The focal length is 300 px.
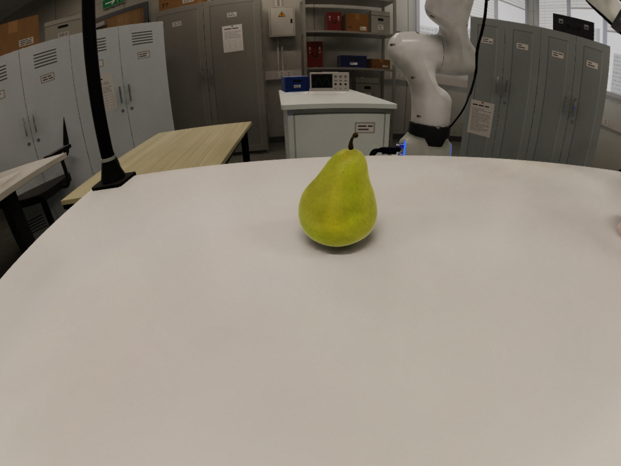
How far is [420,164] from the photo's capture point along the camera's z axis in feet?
1.64

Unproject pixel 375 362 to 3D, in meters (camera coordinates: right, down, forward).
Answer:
(0.041, 0.082, 0.172)

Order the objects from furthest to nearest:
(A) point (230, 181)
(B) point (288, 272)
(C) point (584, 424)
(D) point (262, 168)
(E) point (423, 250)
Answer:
(D) point (262, 168)
(A) point (230, 181)
(E) point (423, 250)
(B) point (288, 272)
(C) point (584, 424)

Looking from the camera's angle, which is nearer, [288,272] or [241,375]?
[241,375]

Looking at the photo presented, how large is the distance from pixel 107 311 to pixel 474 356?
0.29 metres

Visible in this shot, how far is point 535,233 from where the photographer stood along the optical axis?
11.49 inches

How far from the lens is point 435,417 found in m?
0.13

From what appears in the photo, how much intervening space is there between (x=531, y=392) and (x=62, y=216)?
2.021 feet

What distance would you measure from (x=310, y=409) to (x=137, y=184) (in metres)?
0.48

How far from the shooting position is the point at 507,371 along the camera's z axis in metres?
0.15

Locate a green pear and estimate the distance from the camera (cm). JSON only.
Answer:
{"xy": [336, 199], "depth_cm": 24.8}

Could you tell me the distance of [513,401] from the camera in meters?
0.13

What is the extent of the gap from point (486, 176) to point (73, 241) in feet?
2.14

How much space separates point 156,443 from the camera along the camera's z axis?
0.12 m

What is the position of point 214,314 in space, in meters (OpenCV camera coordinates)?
(-0.073, 0.061, 0.210)

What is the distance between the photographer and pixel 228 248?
0.28 meters

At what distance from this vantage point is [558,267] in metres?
0.23

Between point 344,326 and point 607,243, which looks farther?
point 607,243
